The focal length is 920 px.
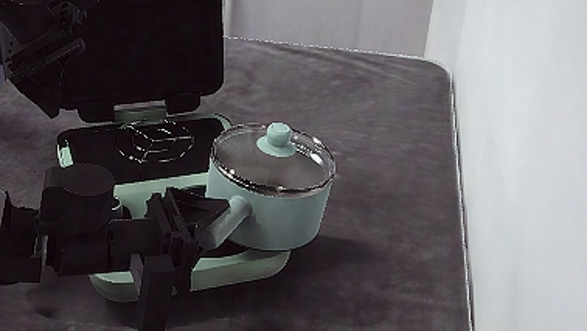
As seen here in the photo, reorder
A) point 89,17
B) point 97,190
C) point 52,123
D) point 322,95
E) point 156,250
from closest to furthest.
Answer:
1. point 97,190
2. point 156,250
3. point 89,17
4. point 52,123
5. point 322,95

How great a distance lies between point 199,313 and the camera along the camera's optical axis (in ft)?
3.77

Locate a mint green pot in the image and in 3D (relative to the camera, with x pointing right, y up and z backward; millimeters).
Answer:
(253, 224), at (-48, -72, -1124)

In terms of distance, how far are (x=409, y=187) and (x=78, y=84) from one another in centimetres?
51.5

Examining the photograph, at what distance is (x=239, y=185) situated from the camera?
1104 mm

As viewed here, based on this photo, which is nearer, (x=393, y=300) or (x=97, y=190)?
(x=97, y=190)

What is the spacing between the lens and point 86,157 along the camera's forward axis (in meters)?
1.32

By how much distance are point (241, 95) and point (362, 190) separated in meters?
0.32

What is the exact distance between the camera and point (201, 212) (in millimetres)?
1056

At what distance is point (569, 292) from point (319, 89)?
0.94 m

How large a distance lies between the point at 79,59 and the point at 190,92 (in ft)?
0.56

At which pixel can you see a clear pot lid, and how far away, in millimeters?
(246, 148), 1141 millimeters

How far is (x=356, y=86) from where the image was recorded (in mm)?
1651

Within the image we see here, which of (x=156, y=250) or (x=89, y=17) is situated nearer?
(x=156, y=250)

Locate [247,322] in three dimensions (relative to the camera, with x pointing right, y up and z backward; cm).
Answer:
(-5.7, -19.4, -114.0)

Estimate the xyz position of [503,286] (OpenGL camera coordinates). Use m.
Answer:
(0.234, -0.135, -1.016)

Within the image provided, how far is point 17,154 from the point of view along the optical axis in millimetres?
1403

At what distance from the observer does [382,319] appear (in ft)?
3.81

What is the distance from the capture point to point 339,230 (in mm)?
1304
